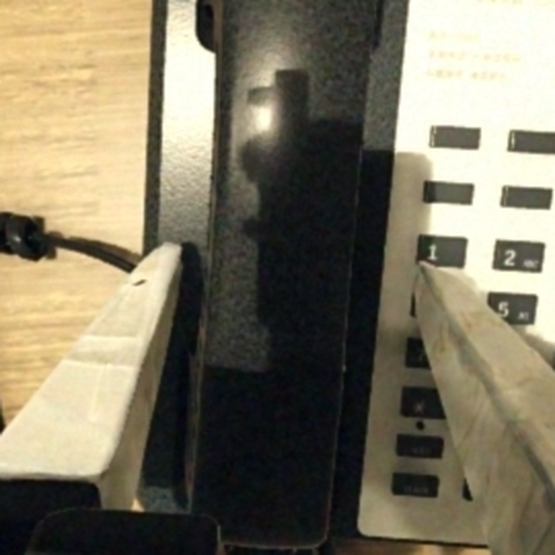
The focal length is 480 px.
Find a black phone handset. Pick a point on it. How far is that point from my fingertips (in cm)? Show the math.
Where the fingertips would meet: pixel (301, 269), depth ≈ 12.0 cm
Black phone handset: pixel (276, 371), depth ≈ 11.0 cm
Ahead = object depth - fingertip depth = 11.0 - 12.0 = -1.0 cm
Right of the fingertips ≈ -0.7 cm
Down from the fingertips ≈ 2.2 cm
Distance = sqrt(ahead^2 + right^2 + down^2) = sqrt((-1.0)^2 + (-0.7)^2 + 2.2^2) = 2.5 cm
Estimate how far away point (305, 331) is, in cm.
10.7
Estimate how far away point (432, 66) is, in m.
0.133
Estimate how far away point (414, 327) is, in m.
0.142
